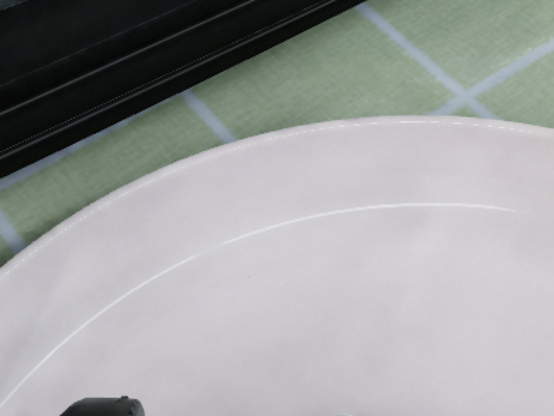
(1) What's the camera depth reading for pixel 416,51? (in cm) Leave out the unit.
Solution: 23.3
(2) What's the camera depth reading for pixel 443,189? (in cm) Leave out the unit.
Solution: 19.9
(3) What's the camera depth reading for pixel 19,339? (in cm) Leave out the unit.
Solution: 17.9
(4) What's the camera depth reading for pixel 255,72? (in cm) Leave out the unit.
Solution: 23.0
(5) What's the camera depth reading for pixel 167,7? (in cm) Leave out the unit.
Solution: 22.6
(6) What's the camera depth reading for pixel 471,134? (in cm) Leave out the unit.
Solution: 19.1
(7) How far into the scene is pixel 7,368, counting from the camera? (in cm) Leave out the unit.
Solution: 17.9
